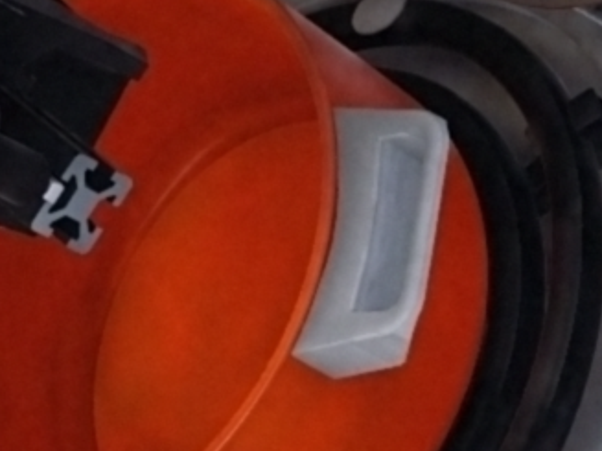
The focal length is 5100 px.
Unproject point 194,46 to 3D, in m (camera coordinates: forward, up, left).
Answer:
(0.721, 0.025, 0.015)

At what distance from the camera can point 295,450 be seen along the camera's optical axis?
67.0cm

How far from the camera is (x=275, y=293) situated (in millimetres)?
721

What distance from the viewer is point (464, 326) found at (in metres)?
0.69

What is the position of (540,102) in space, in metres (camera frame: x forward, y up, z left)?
(0.705, 0.017, -0.033)

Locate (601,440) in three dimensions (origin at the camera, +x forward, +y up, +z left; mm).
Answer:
(693, -29, -41)

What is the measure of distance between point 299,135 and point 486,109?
27 mm

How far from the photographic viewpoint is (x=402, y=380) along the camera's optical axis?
0.68 m

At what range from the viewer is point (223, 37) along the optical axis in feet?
2.35

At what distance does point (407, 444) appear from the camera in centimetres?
68.4

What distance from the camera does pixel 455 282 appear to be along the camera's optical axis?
68.6cm

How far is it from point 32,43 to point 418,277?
76mm

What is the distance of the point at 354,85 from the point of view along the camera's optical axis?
68.2 centimetres

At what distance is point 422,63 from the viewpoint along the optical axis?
29.07 inches
